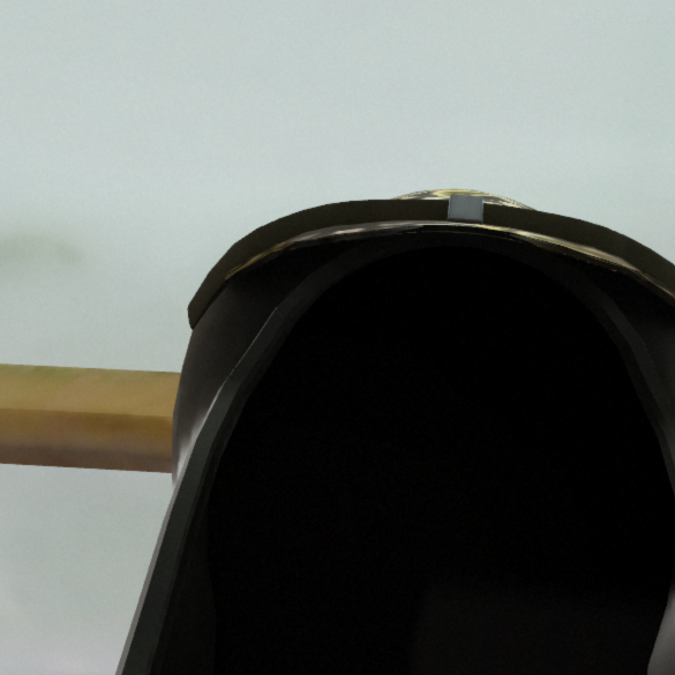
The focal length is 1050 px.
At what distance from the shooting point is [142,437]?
325 millimetres

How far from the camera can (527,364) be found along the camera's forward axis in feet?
0.69

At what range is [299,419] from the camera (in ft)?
0.64

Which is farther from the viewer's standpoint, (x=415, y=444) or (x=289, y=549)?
(x=415, y=444)

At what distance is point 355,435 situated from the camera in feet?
0.62

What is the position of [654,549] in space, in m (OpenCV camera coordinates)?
(0.050, 0.033, 0.165)

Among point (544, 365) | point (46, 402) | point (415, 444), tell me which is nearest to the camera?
point (415, 444)

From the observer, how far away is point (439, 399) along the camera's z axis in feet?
0.66

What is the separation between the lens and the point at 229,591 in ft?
0.51

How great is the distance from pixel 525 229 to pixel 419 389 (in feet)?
0.19

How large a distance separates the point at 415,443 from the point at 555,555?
3.5 centimetres

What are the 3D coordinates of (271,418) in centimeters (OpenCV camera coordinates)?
(-1.2, 1.5, 19.4)

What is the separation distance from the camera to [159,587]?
0.333ft

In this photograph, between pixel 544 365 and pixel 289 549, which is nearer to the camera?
pixel 289 549

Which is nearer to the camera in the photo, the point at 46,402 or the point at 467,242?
the point at 467,242

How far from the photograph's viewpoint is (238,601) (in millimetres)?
154

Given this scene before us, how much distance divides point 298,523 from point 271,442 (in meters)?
0.02

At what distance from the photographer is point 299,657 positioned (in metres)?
0.14

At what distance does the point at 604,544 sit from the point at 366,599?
0.130 ft

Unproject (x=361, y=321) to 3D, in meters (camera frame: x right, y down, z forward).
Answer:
(0.005, -0.003, 0.224)

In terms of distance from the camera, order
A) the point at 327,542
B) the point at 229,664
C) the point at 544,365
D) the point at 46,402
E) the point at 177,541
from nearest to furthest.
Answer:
1. the point at 177,541
2. the point at 229,664
3. the point at 327,542
4. the point at 544,365
5. the point at 46,402

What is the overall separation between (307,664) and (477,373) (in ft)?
0.26

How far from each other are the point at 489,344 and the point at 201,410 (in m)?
0.10
